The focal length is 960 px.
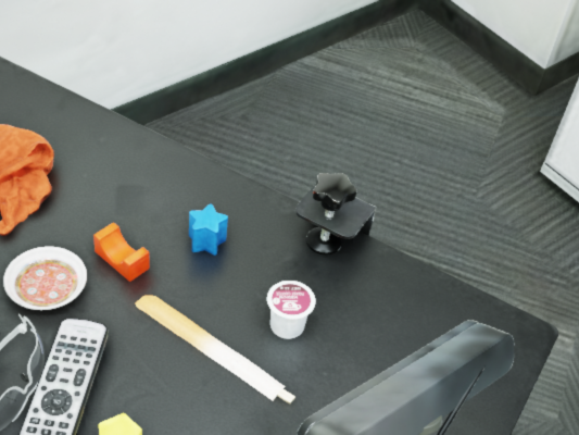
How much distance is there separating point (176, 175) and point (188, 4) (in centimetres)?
118.6

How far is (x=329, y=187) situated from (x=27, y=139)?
1.217 ft

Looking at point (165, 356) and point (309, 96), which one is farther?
point (309, 96)

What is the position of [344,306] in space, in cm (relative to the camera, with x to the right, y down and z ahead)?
(6.1, 9.8, 106.5)

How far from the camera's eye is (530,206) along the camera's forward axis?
2396mm

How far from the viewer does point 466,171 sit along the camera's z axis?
2.458m

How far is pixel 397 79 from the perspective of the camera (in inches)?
105.48

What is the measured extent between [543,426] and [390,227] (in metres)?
0.592

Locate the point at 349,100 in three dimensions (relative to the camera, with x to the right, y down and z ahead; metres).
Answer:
(0.161, -0.315, 2.599)

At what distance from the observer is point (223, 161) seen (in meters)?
2.394

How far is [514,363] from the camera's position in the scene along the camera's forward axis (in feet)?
3.391

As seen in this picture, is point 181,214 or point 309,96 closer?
point 181,214

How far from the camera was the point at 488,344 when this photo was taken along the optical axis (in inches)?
24.56

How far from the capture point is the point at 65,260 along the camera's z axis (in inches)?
41.77

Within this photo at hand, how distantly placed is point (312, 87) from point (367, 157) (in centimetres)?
29.2

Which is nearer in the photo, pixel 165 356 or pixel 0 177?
pixel 165 356

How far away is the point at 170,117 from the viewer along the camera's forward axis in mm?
2482
